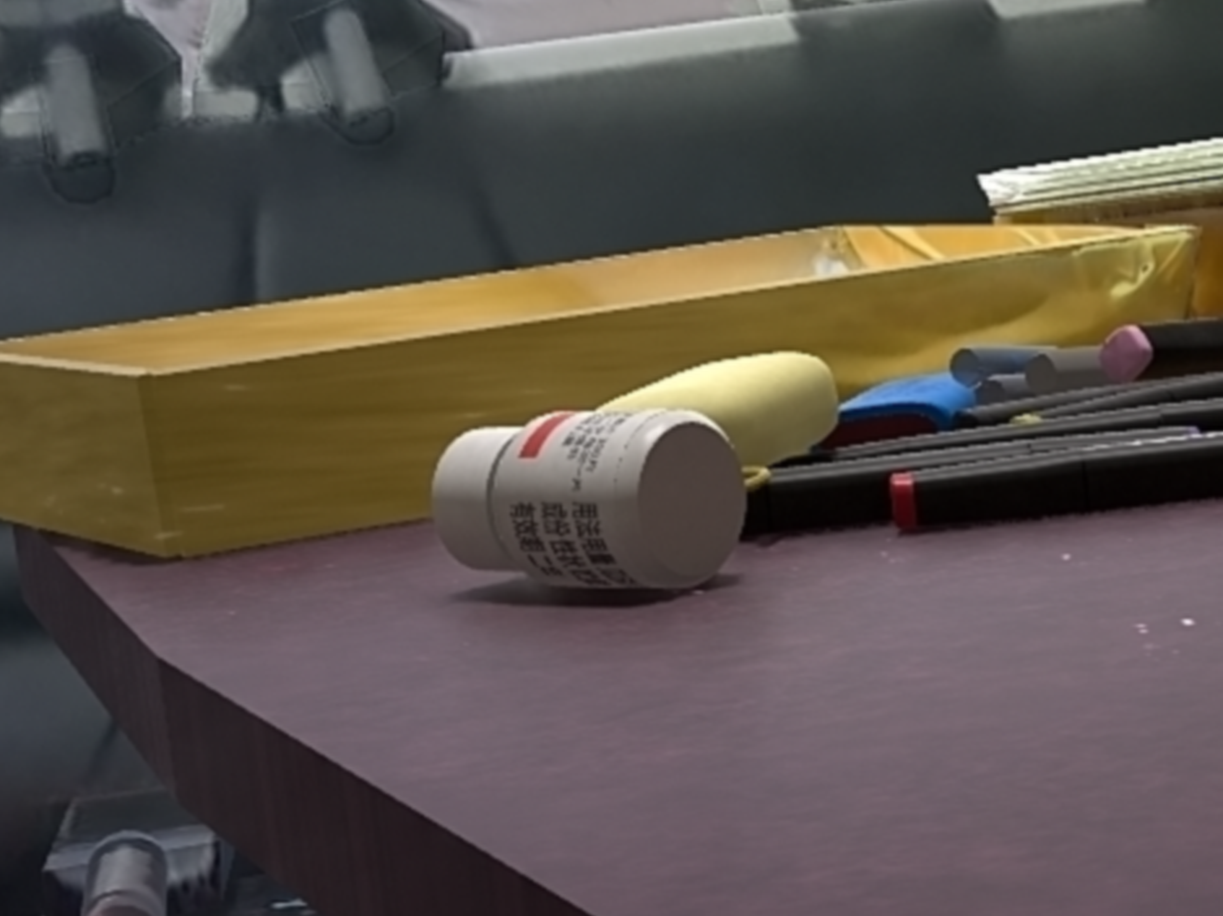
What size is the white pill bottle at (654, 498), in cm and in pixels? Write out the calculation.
Physical size ≈ 5.2 cm
Opposite edges: (491, 498), (746, 498)
Size in the image = 746 - 491 = 255 px
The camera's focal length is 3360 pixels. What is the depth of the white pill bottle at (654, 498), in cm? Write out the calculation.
Depth = focal length * physical size / size in the image = 3360 * 5.2 / 255 = 68.5 cm
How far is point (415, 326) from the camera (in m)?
1.077
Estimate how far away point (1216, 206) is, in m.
1.145
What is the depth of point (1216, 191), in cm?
114.5
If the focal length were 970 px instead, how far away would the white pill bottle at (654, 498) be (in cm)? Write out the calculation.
Depth = focal length * physical size / size in the image = 970 * 5.2 / 255 = 19.8 cm
